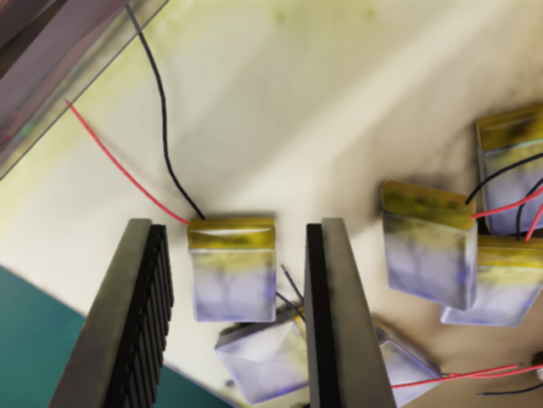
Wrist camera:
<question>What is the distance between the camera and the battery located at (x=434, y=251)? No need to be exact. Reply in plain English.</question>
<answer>It's 14 cm away.</answer>
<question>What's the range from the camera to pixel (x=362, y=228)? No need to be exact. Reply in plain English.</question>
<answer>The camera is 15 cm from pixel (x=362, y=228).</answer>
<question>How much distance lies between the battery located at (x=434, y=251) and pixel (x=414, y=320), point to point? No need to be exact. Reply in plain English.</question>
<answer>It comes to 3 cm.</answer>
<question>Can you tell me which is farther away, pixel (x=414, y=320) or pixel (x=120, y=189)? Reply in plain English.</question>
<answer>Pixel (x=414, y=320) is farther.</answer>
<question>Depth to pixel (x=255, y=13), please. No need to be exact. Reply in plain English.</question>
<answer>The camera is 12 cm from pixel (x=255, y=13).</answer>
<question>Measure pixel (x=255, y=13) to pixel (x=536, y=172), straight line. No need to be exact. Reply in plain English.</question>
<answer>I'd say 7 cm.</answer>
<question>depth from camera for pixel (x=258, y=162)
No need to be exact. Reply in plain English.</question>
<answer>Approximately 14 cm.</answer>
